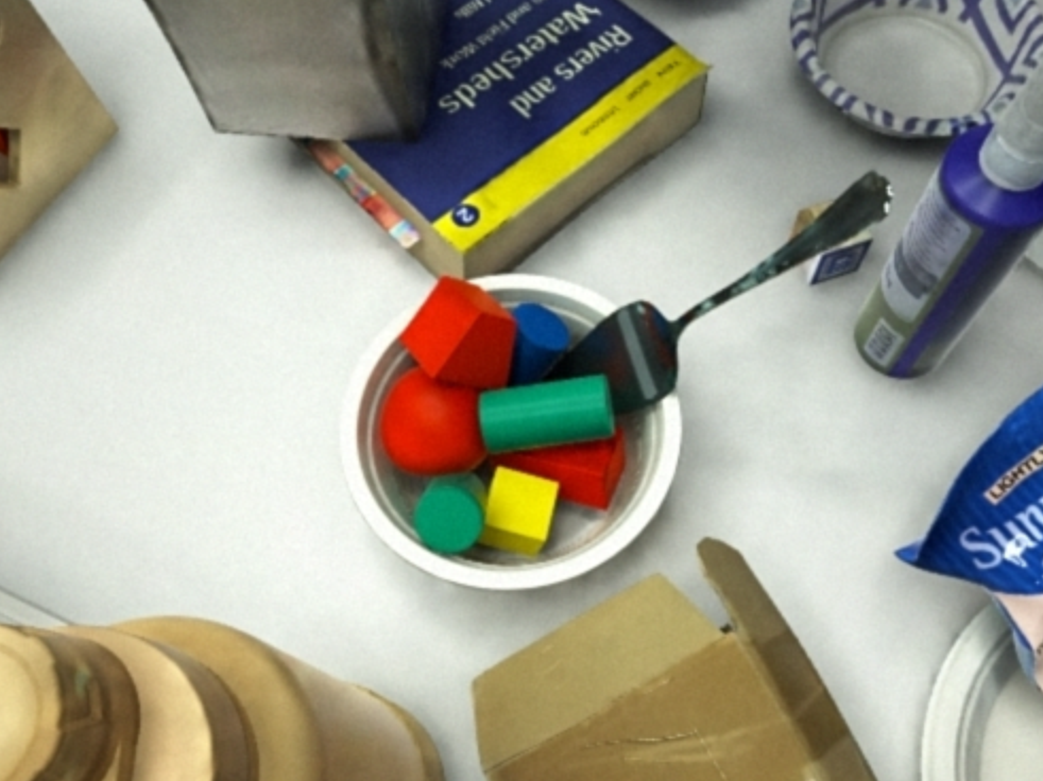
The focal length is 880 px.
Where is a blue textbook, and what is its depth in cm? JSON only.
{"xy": [534, 85], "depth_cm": 49.0}
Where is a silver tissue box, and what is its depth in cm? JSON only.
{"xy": [340, 37], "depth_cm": 41.3}
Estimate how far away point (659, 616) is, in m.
0.360
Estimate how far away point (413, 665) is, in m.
0.421
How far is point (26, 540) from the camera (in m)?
0.444
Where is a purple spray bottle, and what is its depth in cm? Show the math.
Location: (965, 251)
Endpoints: (905, 228), (1003, 282)
Apparent size = sqrt((1003 - 905)^2 + (282 - 228)^2) = 112 px
Real size ≈ 4.8 cm
Depth = focal length * real size / apparent size = 880 * 4.8 / 112 = 37.7 cm
